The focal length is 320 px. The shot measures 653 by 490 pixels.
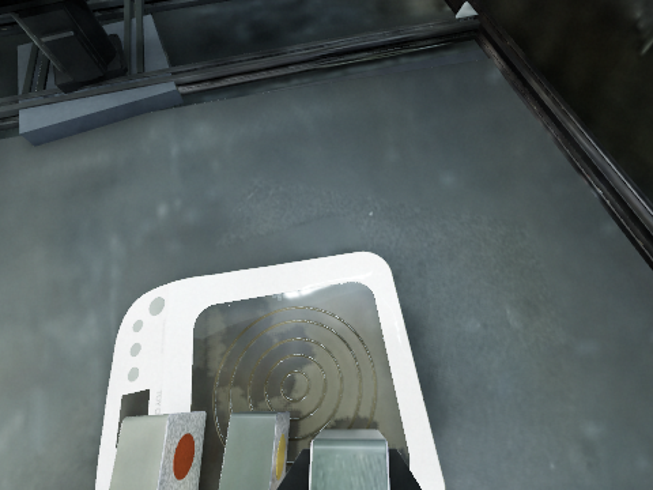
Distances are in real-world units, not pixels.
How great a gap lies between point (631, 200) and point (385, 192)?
19.6 cm

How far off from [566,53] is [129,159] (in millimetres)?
418

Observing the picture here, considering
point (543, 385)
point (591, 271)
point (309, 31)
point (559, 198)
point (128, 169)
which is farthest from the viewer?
point (309, 31)

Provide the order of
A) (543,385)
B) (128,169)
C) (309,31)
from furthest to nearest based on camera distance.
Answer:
(309,31), (128,169), (543,385)

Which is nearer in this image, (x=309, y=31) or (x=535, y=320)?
(x=535, y=320)

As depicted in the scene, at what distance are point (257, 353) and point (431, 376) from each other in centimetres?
11.5

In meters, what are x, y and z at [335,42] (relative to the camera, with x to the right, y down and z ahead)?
(0.011, -0.219, 0.350)

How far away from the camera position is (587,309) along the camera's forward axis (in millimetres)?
223

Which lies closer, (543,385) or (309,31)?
(543,385)

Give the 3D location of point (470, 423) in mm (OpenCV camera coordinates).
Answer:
(92, 114, 198)

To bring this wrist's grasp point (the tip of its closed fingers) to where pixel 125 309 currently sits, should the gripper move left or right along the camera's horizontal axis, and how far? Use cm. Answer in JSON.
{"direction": "left", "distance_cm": 15.2}

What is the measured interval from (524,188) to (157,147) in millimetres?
340

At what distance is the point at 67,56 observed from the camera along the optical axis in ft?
1.01

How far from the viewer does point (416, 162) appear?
293 millimetres

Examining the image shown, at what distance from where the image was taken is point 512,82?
328mm

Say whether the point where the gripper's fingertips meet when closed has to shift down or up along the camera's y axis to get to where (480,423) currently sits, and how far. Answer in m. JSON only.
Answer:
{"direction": "down", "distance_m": 0.046}

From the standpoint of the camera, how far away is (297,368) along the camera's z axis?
0.19m

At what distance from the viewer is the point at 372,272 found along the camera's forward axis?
21.2cm

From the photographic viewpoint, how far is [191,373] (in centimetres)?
19.2

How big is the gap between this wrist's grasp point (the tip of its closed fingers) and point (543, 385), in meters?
0.17

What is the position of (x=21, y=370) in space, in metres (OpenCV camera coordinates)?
(-0.204, 0.085, 0.235)

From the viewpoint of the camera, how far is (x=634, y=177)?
25.6cm

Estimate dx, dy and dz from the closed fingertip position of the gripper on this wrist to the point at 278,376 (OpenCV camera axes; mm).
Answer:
(-33, 7, 87)

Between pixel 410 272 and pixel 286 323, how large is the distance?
0.340 feet

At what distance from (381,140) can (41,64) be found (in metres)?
0.36

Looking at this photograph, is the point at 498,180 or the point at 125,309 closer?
the point at 125,309

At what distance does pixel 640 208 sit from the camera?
0.774 feet
